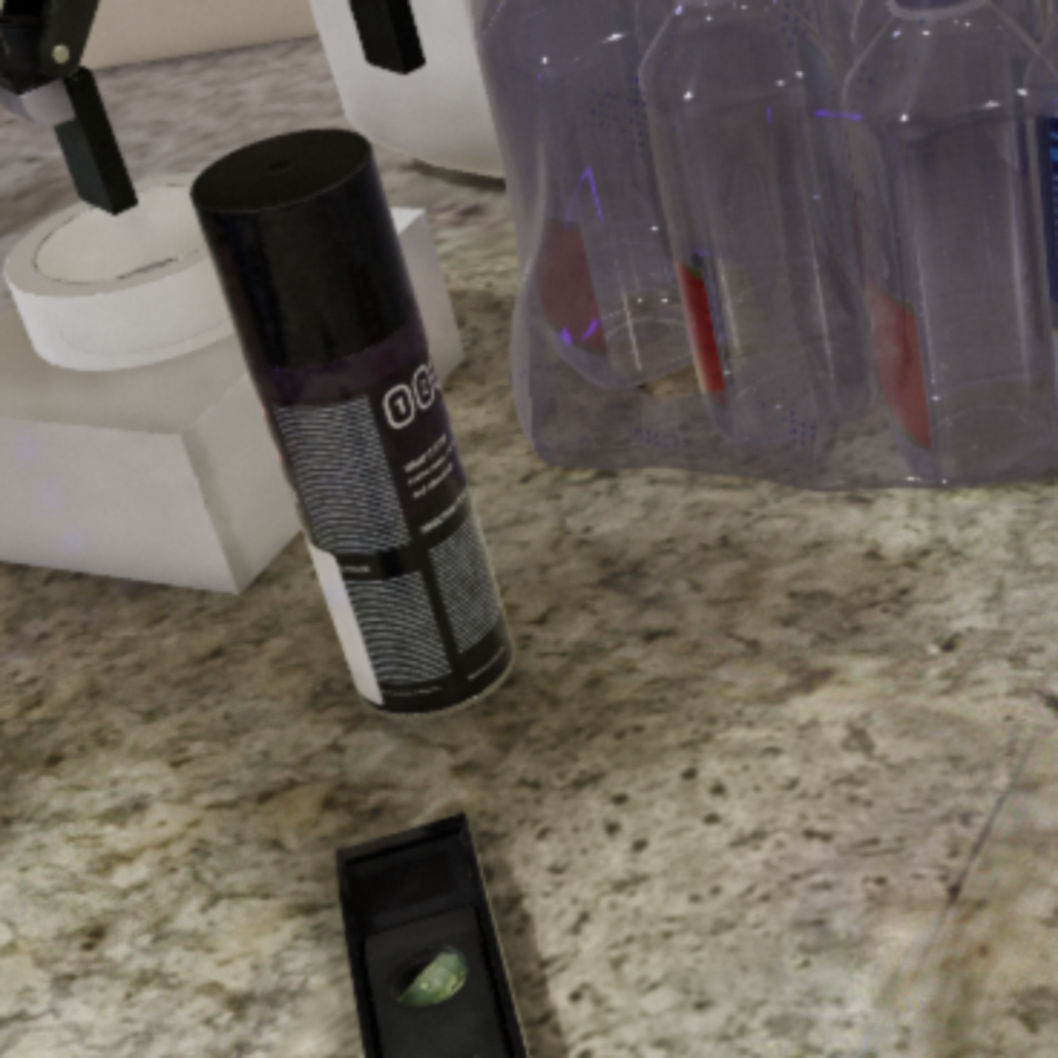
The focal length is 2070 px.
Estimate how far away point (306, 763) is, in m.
0.635
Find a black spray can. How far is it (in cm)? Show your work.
Position in the image: (395, 524)
Endpoints: (307, 545), (473, 498)
Apparent size = √((473 − 307)² + (545 − 498)²) = 173 px
Physical size ≈ 5.1 cm
Depth = focal length × physical size / apparent size = 2070 × 5.1 / 173 = 61.0 cm
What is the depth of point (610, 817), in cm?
58.6
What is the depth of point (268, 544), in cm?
73.1
